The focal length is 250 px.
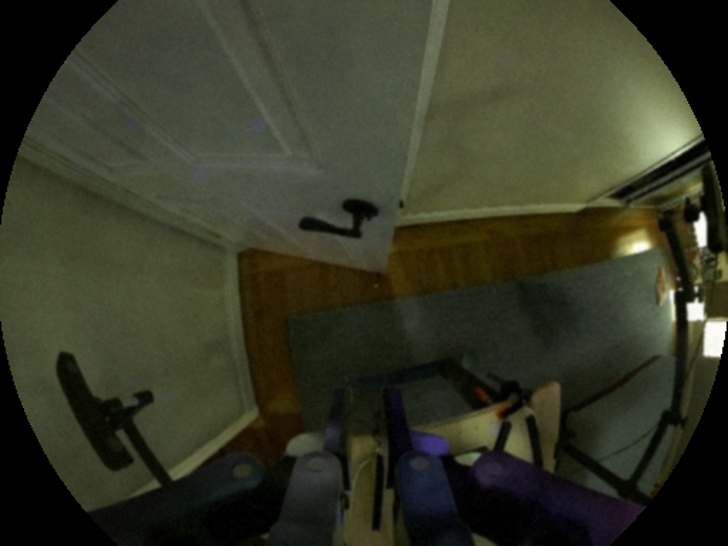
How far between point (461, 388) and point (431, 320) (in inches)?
19.95

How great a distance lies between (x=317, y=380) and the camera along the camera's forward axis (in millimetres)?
1262

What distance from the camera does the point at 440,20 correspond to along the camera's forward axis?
236mm

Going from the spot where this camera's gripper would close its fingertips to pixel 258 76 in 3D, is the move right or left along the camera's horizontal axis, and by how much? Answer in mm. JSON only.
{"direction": "left", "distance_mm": 91}

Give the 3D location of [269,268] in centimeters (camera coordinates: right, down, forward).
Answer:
(-53.4, -2.8, 136.1)

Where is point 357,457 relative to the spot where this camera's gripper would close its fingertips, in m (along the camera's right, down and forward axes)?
(-0.016, 0.360, 0.371)

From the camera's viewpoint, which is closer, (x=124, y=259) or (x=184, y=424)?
(x=124, y=259)

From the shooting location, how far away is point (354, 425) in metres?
1.217

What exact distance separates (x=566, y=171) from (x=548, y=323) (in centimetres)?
89.4

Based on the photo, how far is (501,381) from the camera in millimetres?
581

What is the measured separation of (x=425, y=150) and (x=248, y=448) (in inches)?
72.30

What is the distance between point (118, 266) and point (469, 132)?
1134mm

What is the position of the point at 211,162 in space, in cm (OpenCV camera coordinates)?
(-24.9, -17.9, 33.2)

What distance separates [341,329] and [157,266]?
3.035 ft

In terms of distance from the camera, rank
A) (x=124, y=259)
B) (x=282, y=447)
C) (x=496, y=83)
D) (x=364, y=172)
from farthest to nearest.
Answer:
(x=282, y=447), (x=124, y=259), (x=496, y=83), (x=364, y=172)

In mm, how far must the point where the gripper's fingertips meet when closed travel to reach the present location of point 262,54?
243

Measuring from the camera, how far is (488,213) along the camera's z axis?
1.268m

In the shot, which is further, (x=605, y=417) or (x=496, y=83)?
(x=605, y=417)

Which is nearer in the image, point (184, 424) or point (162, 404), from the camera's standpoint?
point (162, 404)

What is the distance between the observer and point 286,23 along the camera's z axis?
0.098 metres

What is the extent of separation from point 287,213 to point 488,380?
1309 mm

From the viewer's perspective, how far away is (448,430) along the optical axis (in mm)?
459

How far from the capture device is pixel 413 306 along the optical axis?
1.283m

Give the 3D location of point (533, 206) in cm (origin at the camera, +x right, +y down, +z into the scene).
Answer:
(97.9, -38.1, 119.4)

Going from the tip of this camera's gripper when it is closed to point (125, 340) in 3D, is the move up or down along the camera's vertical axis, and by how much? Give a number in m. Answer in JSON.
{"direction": "down", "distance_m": 0.158}

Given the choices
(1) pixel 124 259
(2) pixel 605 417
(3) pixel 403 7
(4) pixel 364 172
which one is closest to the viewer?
(3) pixel 403 7

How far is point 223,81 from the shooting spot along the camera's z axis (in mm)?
152
